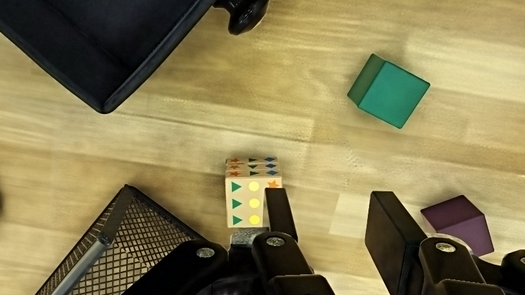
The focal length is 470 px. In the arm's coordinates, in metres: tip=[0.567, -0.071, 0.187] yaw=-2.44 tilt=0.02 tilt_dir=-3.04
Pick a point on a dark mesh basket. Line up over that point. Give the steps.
Dark mesh basket: pixel (67, 281)
Where the gripper would land: (293, 130)
Offset right in the image ≈ -0.111 m
Offset up in the image ≈ -0.060 m
Image right, in the arm's axes = (cos(yaw), sin(yaw)) = (cos(-2.44), sin(-2.44)) = (-0.764, -0.645)
Image up, in the arm's axes = (-sin(yaw), cos(yaw)) = (0.645, -0.764)
Move = offset right · image right + offset up · image up = -0.111 · (-0.764, -0.645) + (-0.060) · (0.645, -0.764) = (0.046, 0.117) m
New position = tip + move = (0.567, -0.071) + (0.046, 0.117) = (0.613, 0.046) m
Length of the move = √(0.046² + 0.117²) = 0.126 m
Lined up before moving (within 0.02 m)? 0.126 ≥ 0.02, so no
